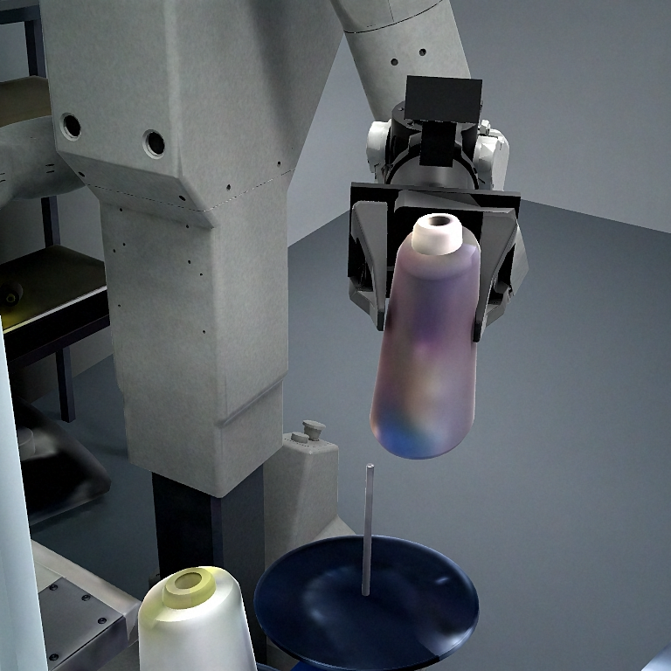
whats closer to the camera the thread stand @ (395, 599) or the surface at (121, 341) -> the thread stand @ (395, 599)
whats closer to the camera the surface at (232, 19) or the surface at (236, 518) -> the surface at (232, 19)
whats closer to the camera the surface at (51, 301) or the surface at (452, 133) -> the surface at (452, 133)
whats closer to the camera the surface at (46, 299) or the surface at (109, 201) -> the surface at (109, 201)
